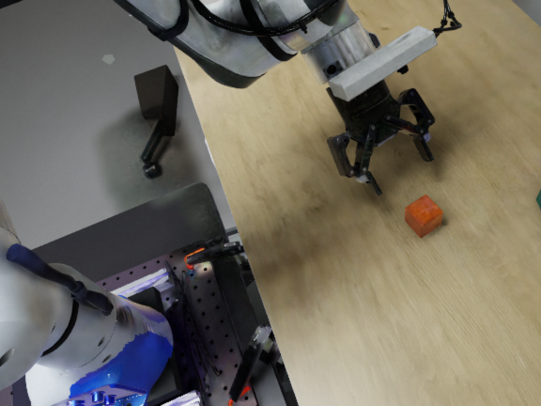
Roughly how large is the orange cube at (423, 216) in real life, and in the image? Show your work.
Real span ≈ 5.3 cm
Edges: (412, 203), (435, 229)
Apparent span = √((435 − 412)² + (229 − 203)²) = 35 px
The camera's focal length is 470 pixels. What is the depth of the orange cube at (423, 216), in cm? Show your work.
Distance = focal length × real span ÷ apparent span = 470 × 5.3 ÷ 35 = 71.2 cm
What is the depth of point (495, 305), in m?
0.629
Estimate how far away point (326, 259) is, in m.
0.705
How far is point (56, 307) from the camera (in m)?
0.458
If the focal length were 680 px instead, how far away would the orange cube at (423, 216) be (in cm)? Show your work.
Distance = focal length × real span ÷ apparent span = 680 × 5.3 ÷ 35 = 103.0 cm
